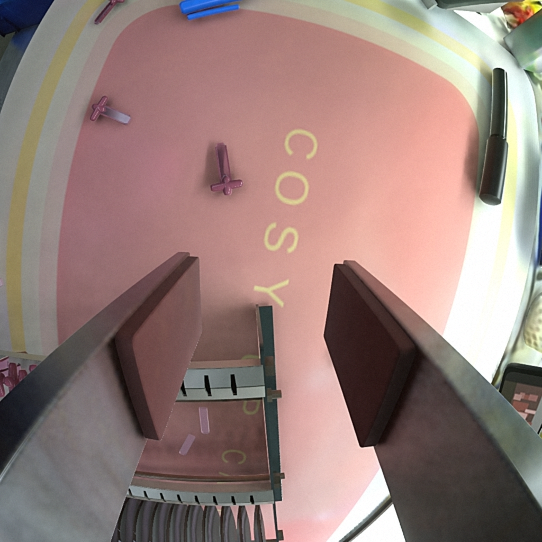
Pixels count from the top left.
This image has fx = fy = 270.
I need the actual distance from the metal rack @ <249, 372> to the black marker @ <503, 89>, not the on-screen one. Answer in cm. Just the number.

28.1

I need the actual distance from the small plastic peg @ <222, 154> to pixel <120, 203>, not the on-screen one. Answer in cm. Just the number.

6.7

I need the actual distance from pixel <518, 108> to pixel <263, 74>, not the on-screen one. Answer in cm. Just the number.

24.9

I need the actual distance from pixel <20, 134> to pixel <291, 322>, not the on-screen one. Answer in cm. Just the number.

24.1

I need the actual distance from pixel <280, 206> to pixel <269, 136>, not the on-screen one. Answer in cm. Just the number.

4.2

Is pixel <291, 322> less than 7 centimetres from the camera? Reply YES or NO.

NO

